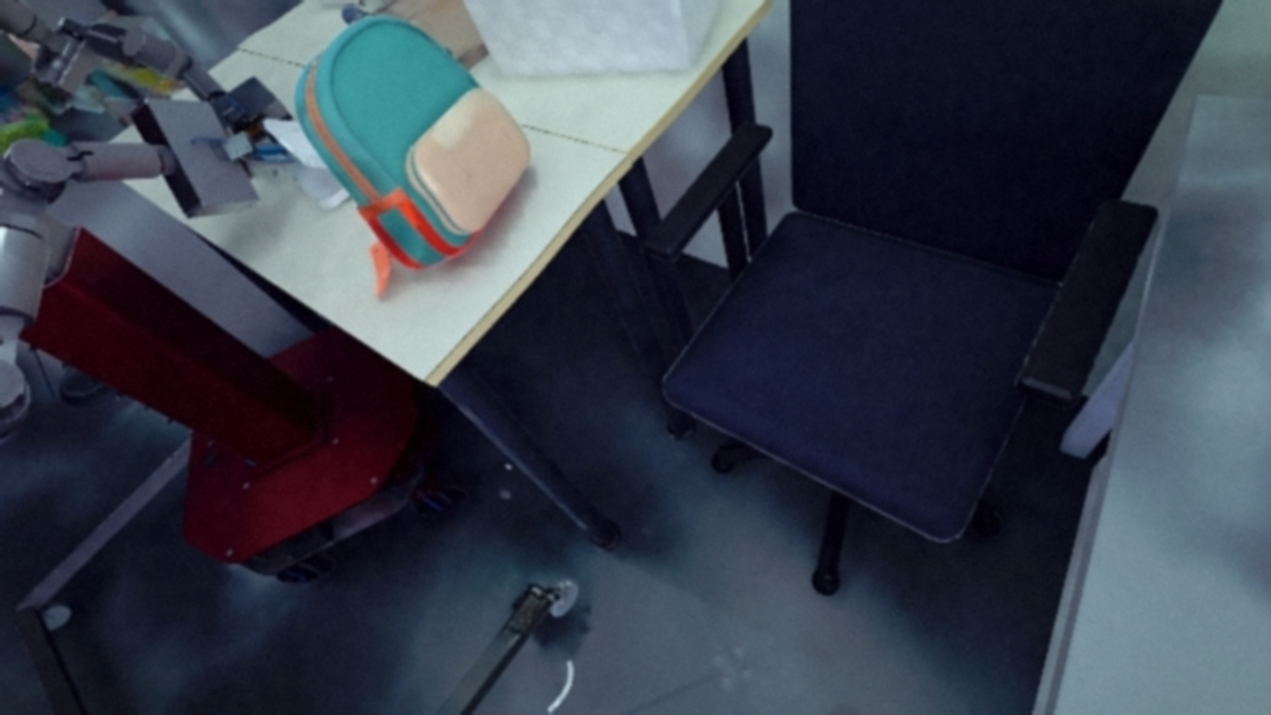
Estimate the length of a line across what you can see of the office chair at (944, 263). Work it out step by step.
Actual span ≈ 53.7 cm
Endpoints: (711, 162), (1107, 334)
Span in the image = sqrt((1107 - 711)^2 + (334 - 162)^2) = 432 px
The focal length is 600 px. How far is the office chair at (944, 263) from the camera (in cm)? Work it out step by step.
Distance = focal length * actual span / span in the image = 600 * 53.7 / 432 = 74.6 cm
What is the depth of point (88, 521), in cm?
175.9
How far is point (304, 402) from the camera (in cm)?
128.7
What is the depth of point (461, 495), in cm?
142.5
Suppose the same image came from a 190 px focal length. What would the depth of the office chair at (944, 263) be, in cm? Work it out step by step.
Distance = focal length * actual span / span in the image = 190 * 53.7 / 432 = 23.6 cm
